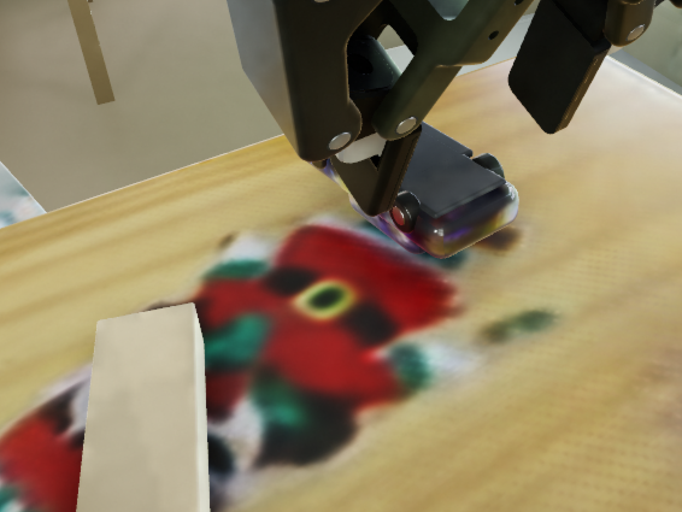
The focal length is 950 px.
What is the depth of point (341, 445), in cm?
21.2
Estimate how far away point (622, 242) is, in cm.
26.7
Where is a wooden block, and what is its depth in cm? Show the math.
Position in the image: (118, 483)
Endpoints: (85, 428), (207, 428)
Size in the image = 207 − 85 = 122 px
Actual size ≈ 2.6 cm
Distance from the camera = focal length × actual size / size in the image = 950 × 2.6 / 122 = 20.2 cm
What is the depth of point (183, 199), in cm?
30.6
